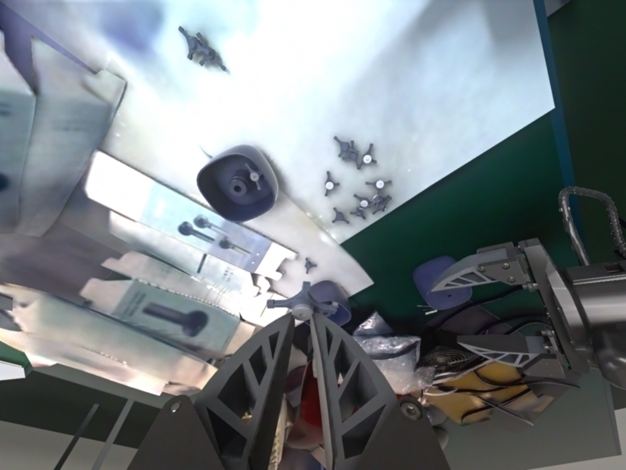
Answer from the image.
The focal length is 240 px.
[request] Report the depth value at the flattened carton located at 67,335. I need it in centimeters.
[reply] 34.4 cm.
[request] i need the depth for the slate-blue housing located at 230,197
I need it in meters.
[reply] 0.344 m.
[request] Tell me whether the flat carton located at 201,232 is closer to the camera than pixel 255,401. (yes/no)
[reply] No.
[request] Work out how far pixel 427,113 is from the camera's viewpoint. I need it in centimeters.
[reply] 29.9 cm.
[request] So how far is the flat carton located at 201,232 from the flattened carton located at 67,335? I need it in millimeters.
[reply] 237 mm.
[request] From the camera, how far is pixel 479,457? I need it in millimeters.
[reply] 1326 mm.
